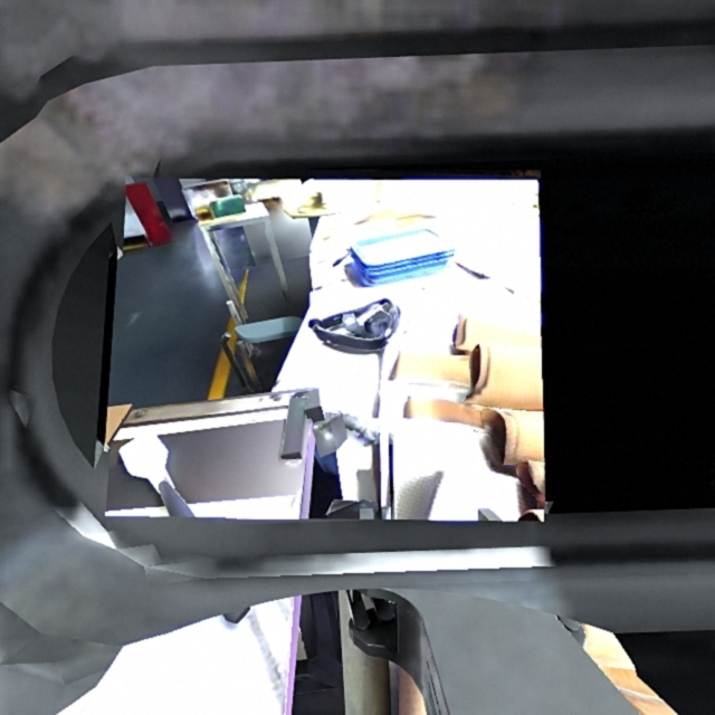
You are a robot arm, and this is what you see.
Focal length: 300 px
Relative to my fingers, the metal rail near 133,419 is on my left.
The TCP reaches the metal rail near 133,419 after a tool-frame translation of 334 mm left, 46 mm up and 192 mm forward.
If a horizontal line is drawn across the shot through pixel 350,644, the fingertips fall above it.
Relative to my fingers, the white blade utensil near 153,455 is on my left.
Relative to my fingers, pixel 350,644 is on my left.
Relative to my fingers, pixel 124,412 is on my left.
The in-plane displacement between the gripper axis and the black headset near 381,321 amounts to 0 mm left and 215 mm up.
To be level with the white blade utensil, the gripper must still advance 140 mm.
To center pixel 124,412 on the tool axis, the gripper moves 347 mm left and 54 mm up.
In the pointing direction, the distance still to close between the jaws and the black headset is 360 mm.
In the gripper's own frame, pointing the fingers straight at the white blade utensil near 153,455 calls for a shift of 269 mm left and 12 mm up.
